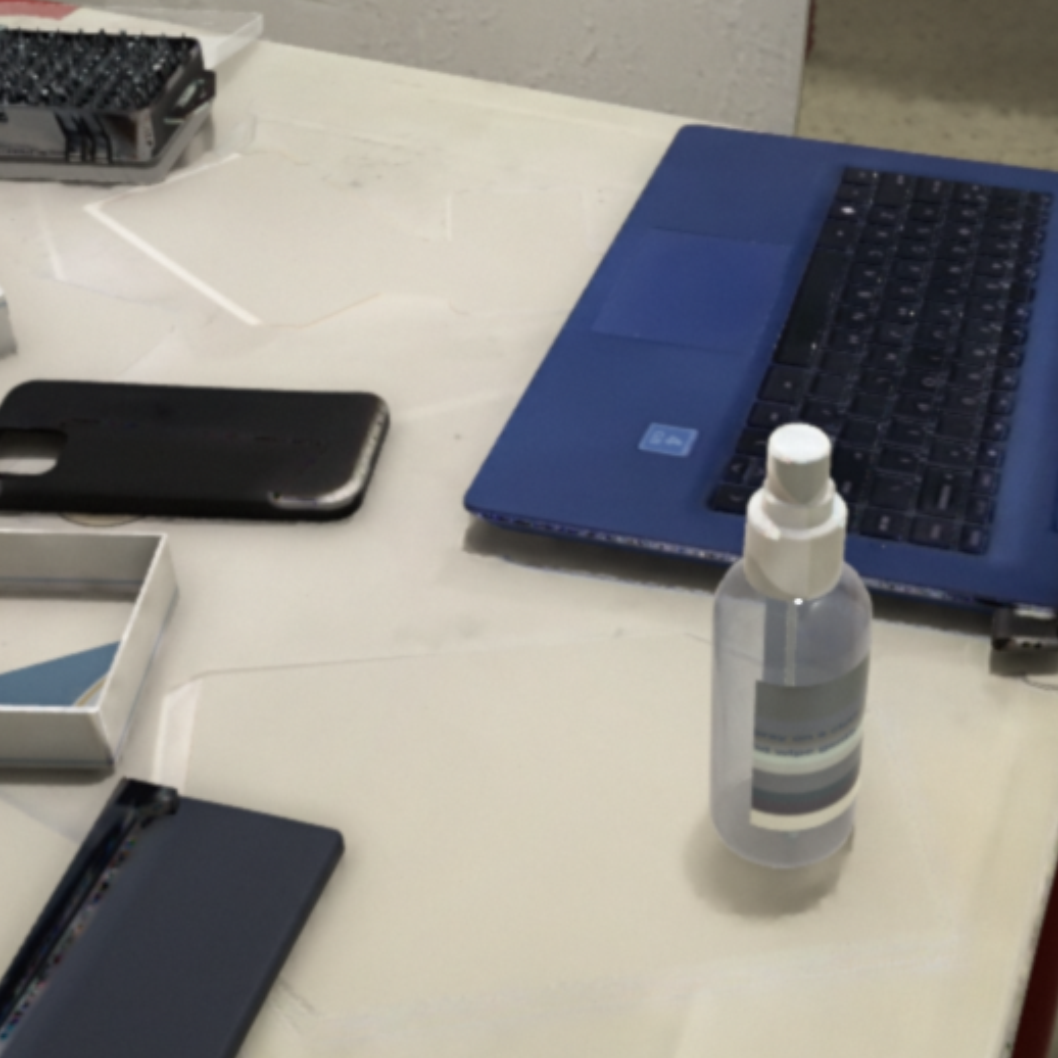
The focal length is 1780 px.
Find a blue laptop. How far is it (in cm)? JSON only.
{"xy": [1024, 450], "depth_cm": 69.5}
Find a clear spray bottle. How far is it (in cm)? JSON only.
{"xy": [758, 805], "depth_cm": 52.3}
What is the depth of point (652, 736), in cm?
58.7
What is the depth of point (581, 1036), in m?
0.494
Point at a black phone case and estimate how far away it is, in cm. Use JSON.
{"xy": [174, 427], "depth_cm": 70.4}
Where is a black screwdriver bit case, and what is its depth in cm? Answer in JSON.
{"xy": [115, 56], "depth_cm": 92.8}
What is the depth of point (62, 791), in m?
0.566
